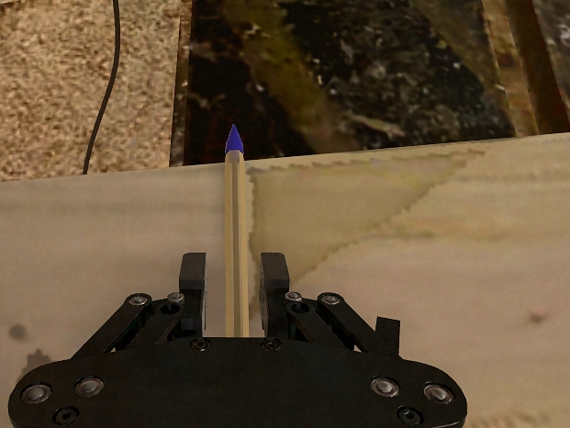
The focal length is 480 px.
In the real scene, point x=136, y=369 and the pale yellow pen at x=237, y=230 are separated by 0.082 m, point to point.
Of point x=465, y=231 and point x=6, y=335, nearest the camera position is point x=6, y=335.
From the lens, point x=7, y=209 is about 0.173 m away.
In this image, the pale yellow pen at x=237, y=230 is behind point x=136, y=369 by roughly 0.076 m.
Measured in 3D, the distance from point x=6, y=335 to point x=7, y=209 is 0.049 m.
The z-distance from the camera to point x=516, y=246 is 0.191 m.
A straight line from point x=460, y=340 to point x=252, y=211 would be 0.085 m long.
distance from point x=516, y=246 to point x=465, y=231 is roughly 0.019 m
